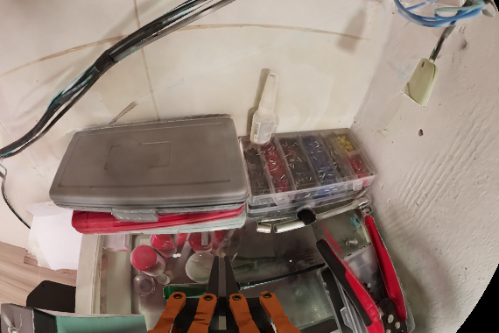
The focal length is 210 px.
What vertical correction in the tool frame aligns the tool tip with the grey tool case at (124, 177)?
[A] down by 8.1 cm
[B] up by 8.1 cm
[B]
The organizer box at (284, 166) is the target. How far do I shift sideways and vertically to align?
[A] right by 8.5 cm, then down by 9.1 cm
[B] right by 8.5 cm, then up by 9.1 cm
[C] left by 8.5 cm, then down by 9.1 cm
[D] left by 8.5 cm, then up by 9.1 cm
[B]
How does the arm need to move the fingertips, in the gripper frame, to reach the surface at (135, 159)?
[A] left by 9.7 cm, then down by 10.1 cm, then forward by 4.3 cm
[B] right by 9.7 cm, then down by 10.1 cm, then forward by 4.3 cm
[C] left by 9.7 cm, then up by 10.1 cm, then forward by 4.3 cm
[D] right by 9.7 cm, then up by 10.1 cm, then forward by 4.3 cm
[C]
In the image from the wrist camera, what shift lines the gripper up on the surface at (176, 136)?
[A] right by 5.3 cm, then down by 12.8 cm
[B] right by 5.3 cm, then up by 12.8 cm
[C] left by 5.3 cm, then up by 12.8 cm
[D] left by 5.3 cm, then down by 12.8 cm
[C]
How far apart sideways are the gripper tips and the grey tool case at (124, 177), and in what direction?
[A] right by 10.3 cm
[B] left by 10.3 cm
[B]
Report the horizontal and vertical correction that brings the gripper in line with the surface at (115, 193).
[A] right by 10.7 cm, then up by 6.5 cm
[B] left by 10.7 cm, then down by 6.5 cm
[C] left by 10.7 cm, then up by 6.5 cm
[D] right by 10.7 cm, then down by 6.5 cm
[C]
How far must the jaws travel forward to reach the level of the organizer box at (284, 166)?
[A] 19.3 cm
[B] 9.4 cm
[B]
